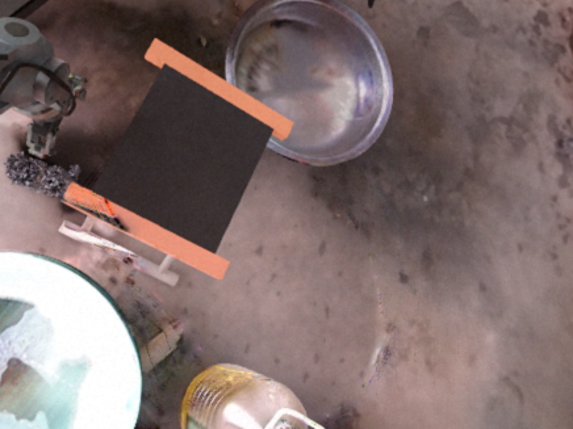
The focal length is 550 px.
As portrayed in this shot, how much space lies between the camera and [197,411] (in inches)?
37.63

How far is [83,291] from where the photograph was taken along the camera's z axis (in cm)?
87.1

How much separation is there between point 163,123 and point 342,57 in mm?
625

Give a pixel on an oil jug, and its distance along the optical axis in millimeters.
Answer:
(256, 421), 835 millimeters

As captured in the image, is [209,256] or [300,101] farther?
[300,101]

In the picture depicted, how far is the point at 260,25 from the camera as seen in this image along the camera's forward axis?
1174mm

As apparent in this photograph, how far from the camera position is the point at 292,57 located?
1243 millimetres

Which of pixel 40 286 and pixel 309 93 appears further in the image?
pixel 309 93

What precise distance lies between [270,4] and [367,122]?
32.5 centimetres

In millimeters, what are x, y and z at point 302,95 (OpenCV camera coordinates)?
(37, -270, 1242)

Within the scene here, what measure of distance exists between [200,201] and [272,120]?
0.575 feet

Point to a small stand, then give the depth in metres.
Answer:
(176,155), 0.787 metres

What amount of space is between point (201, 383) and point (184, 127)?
1.604 ft

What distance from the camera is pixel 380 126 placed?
1187mm

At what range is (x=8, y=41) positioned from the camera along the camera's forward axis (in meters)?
0.607

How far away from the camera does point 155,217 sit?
76.5 centimetres

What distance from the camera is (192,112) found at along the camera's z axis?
0.804 metres

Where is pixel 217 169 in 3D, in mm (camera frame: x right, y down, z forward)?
(-101, -66, 809)

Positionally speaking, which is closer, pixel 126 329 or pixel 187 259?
pixel 187 259
